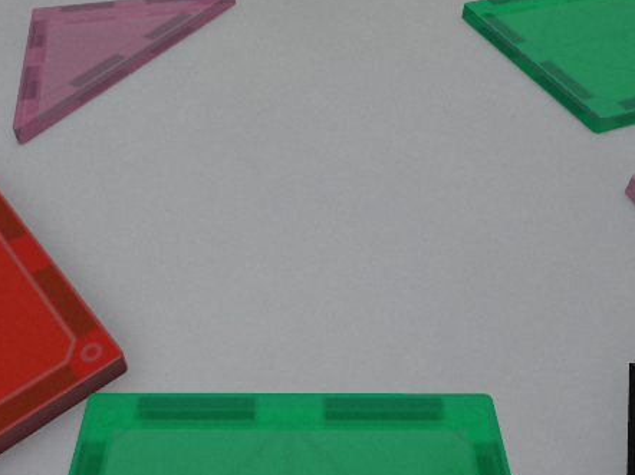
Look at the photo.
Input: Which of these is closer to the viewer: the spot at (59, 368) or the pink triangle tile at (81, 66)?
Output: the spot at (59, 368)
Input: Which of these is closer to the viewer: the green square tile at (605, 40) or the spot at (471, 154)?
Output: the spot at (471, 154)
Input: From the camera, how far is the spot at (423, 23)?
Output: 22.8 cm
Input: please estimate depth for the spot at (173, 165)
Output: 17.1 cm
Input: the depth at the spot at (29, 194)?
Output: 16.2 cm
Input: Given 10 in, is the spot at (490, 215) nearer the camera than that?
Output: yes
